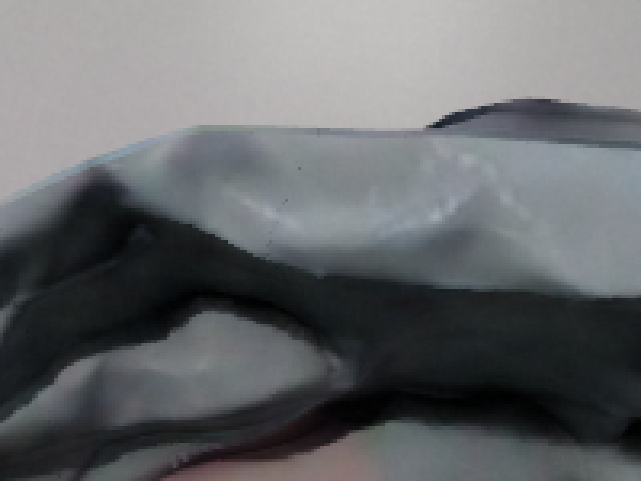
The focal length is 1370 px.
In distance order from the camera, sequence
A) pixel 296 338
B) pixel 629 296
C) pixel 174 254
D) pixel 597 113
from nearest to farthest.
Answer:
1. pixel 629 296
2. pixel 597 113
3. pixel 174 254
4. pixel 296 338

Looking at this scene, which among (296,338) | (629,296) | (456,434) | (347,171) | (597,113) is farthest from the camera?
(456,434)

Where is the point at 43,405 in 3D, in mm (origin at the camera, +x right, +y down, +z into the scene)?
(-69, 41, 337)

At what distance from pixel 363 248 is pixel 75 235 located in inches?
2.56

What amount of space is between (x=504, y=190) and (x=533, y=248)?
0.016 metres

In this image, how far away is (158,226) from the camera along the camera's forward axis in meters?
0.310

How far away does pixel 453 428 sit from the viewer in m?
0.410

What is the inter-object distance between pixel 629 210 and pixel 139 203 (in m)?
0.101

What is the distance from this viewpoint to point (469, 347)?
384 mm

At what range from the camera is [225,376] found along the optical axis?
1.150 feet

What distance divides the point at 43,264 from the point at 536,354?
5.70 inches

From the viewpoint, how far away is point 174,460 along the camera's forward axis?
1.286ft

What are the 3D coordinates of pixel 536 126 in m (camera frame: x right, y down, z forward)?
(0.049, -0.026, 0.317)

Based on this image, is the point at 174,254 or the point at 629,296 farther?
the point at 174,254

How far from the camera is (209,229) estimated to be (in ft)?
0.969

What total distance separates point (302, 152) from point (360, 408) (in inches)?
5.79

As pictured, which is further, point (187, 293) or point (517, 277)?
point (187, 293)

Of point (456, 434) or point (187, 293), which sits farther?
point (456, 434)

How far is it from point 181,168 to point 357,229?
4.1cm

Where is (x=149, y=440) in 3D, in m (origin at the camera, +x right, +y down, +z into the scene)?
(-0.048, 0.056, 0.385)

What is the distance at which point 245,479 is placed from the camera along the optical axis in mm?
402

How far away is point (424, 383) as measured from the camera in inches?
16.28

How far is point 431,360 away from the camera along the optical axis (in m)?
0.395
